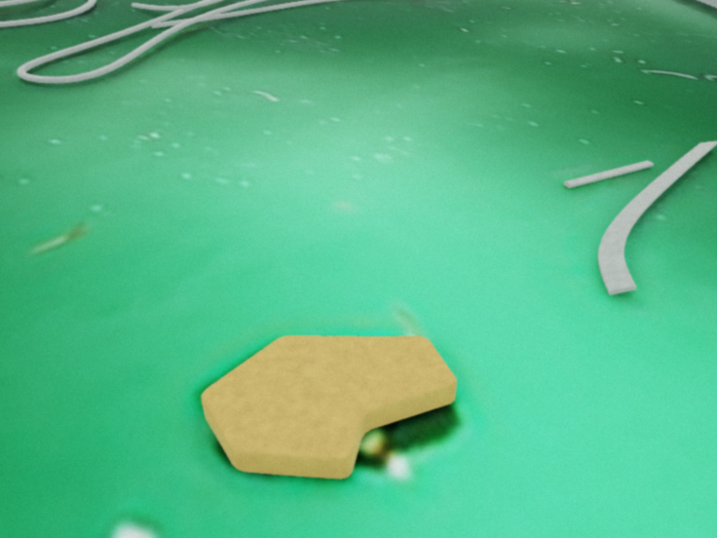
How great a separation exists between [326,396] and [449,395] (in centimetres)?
3.0

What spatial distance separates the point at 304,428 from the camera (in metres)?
0.128

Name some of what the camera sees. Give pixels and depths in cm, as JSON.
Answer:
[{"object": "small yellow sponge scrap", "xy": [383, 381], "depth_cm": 14.0}, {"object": "curved pale shaving", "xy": [613, 255], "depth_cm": 19.2}, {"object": "coiled white strips", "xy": [104, 69], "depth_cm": 36.3}]

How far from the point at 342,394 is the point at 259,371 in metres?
0.022

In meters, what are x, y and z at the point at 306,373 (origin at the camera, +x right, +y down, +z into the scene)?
(-0.013, 0.026, 0.142)

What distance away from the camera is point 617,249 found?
0.638 feet

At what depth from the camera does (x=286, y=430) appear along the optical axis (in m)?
0.128

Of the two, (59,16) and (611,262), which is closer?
(611,262)

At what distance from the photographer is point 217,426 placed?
5.12 inches

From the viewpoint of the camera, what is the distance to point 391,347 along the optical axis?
0.150m

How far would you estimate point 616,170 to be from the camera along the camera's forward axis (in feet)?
0.821

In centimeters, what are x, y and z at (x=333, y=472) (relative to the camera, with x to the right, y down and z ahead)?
(-0.5, 4.3, 12.4)

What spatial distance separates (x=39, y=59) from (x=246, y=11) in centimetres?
19.4

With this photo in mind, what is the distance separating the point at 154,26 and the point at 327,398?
42.7 cm

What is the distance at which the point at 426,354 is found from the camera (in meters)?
0.148

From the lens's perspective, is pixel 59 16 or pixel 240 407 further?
pixel 59 16

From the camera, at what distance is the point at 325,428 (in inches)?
5.05

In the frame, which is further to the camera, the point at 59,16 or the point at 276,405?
the point at 59,16
